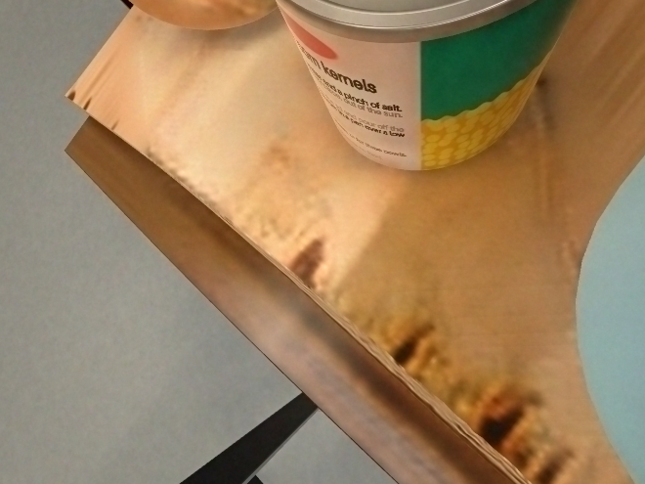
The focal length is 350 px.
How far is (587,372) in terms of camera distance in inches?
0.91

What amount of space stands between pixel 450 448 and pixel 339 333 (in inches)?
1.81

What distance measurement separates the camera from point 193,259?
0.133 m

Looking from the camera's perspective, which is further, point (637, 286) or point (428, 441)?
point (428, 441)

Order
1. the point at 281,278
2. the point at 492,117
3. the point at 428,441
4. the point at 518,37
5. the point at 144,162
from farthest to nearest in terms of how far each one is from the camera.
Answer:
the point at 144,162
the point at 281,278
the point at 428,441
the point at 492,117
the point at 518,37

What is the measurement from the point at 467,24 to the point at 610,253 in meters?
0.040

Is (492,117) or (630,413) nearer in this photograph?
(630,413)

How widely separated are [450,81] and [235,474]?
14.88 inches

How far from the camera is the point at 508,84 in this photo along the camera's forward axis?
0.068m

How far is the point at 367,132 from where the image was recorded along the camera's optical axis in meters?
0.087

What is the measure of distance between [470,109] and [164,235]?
0.117m

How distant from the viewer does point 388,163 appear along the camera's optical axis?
10.1 cm

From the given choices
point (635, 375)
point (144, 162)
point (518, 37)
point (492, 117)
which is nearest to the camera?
point (635, 375)

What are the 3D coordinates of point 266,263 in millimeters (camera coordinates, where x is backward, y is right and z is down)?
(-125, -20, 8)

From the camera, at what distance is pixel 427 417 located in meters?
0.102

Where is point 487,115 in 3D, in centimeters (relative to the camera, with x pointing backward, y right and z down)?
(-7.6, 3.6, -2.8)

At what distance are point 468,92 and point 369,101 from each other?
0.061ft

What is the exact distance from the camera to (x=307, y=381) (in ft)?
0.372

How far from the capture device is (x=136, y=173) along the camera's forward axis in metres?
0.148

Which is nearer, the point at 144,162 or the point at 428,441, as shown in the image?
the point at 428,441

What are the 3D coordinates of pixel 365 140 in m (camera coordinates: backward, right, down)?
(-0.093, 0.011, -0.027)

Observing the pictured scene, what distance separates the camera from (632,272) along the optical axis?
20mm
